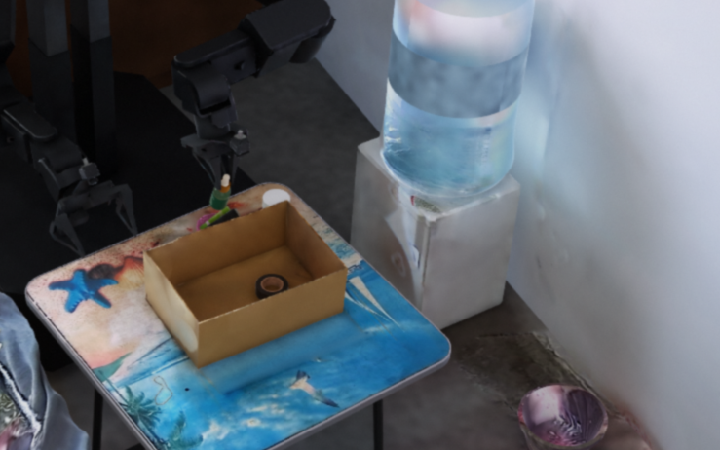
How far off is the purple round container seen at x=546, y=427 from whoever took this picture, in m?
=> 3.22 meters
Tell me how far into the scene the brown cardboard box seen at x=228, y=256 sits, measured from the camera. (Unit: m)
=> 2.85 meters
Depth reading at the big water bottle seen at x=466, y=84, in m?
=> 3.03 meters
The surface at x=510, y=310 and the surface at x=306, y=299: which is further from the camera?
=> The surface at x=510, y=310
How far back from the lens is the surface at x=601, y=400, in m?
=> 3.29 meters
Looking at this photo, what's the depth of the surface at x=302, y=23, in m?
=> 2.81 meters
